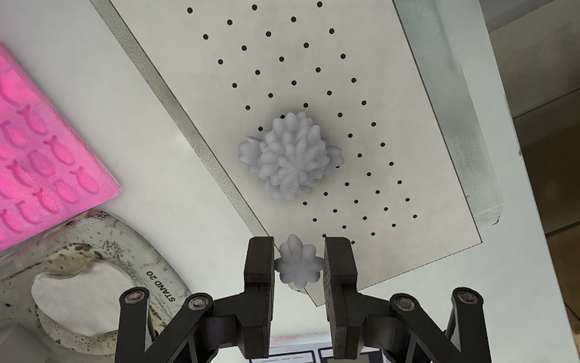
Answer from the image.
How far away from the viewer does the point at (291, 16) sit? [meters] roughly 0.134 m
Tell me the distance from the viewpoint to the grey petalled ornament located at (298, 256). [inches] roughly 4.5 in
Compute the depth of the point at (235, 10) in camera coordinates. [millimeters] roughly 133 mm
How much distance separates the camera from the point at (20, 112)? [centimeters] roughly 29.4 cm
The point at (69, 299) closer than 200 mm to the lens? no
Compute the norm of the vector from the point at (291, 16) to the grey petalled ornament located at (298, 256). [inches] roughly 3.3 in
